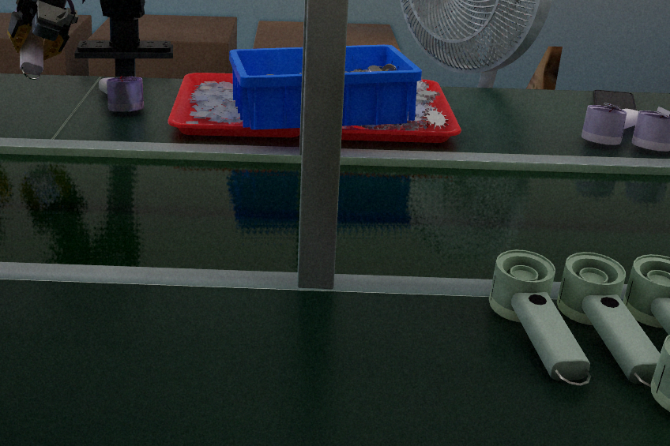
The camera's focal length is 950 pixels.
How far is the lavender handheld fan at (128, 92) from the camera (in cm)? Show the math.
True size ≈ 6.2 cm
Opposite edges: (107, 94), (142, 92)
Size in the image = √((142 − 107)² + (94 − 92)²) = 35 px
Depth = focal length × true size / size in the image = 950 × 6.2 / 35 = 168.3 cm
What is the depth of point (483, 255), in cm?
121.0
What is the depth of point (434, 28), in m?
2.003
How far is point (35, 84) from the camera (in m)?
1.867
